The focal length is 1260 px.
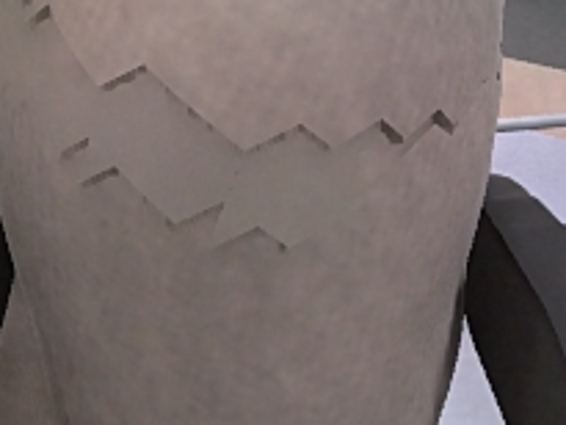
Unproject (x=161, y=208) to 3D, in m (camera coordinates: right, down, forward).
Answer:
(-0.008, 0.000, 0.087)

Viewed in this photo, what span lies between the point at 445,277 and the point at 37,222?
0.033 meters

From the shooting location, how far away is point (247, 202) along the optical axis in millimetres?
86

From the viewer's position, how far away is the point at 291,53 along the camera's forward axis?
0.276 ft

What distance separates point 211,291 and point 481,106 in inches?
1.08

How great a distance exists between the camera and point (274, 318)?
0.295 ft

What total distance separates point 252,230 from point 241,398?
0.013m

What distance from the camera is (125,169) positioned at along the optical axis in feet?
0.289

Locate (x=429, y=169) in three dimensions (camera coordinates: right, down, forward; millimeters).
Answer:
(11, -3, 94)

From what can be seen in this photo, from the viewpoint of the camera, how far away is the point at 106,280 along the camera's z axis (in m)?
0.093

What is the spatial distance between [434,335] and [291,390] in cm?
1.8

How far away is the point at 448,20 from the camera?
0.092 metres

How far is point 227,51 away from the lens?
3.31 inches

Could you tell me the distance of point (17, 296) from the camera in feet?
0.503

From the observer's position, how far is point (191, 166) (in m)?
0.086

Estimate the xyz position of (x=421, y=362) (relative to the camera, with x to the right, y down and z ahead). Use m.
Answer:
(0.011, 0.012, 0.103)

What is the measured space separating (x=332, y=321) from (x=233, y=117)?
0.017m
